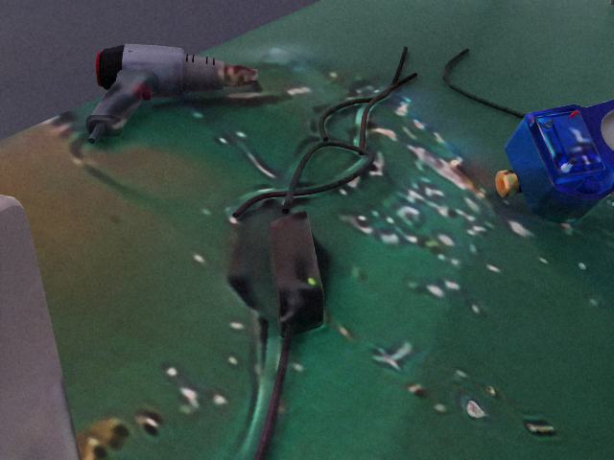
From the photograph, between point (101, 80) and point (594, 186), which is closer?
point (594, 186)

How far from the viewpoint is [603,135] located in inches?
25.22

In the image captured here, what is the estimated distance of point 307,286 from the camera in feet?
1.68

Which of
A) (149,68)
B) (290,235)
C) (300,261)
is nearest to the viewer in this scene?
(300,261)

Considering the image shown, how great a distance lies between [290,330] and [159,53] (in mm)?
642

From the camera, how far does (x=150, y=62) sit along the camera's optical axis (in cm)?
96.6

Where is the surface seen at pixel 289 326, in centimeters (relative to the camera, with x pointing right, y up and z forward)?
(-1.4, -7.5, 49.2)

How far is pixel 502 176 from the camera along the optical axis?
2.217 ft

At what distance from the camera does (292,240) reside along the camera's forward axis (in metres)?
0.57

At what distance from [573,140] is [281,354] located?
36.5cm

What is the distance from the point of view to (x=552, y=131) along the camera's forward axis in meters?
0.63

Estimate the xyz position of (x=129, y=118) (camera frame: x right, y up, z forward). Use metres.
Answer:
(-0.254, 0.160, 0.905)

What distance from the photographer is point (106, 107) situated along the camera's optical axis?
874mm

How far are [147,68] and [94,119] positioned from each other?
6.11 inches

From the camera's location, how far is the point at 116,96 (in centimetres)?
89.9

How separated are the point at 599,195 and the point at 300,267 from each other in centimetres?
29.8

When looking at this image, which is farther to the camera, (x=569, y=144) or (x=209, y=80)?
(x=209, y=80)
